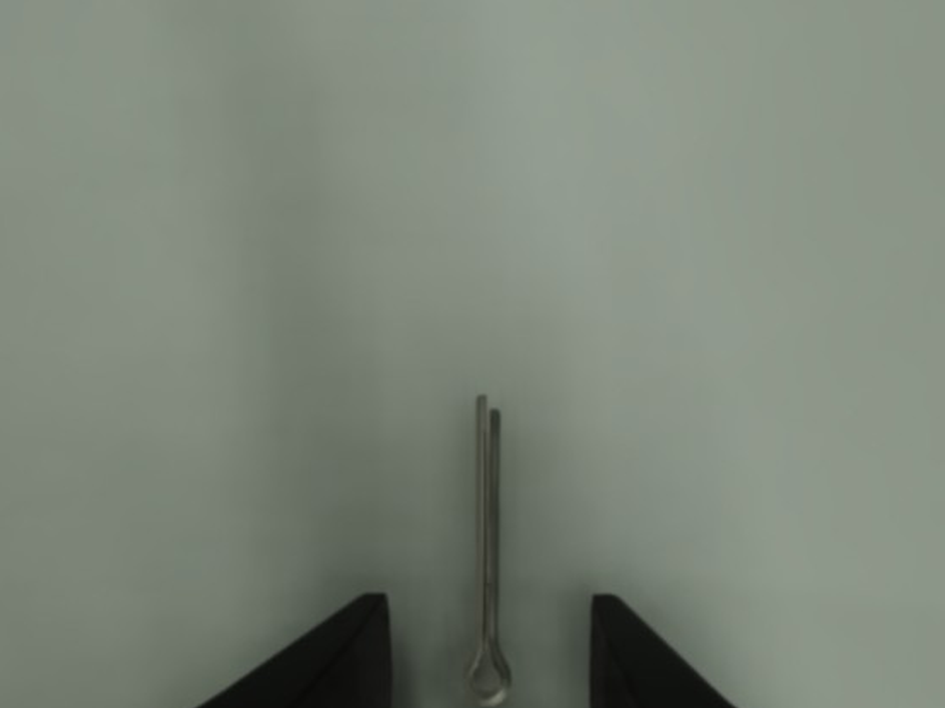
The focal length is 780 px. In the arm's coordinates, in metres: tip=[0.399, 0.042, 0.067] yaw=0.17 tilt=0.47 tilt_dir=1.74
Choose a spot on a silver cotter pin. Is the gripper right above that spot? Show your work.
Silver cotter pin: at (486, 613)
Going straight down, the gripper lands at: (493, 626)
Gap right in the image: about -0.002 m
Gap up in the image: about 0.001 m
Image right, in the arm's axes = (cos(yaw), sin(yaw)) = (cos(0.17), sin(0.17)) = (0.986, 0.169)
Image up, in the arm's axes = (-sin(yaw), cos(yaw)) = (-0.169, 0.986)
Move = gap right * image right + gap up * image up = -0.002 * (0.986, 0.169) + 0.001 * (-0.169, 0.986) = (-0.002, 0.001) m
Goal = tip + move = (0.399, 0.042) + (-0.002, 0.001) = (0.397, 0.043) m
Distance to move = sqrt((-0.002)^2 + 0.001^2) = 0.002 m
Lined up (within 0.02 m)? 0.002 < 0.02, so yes
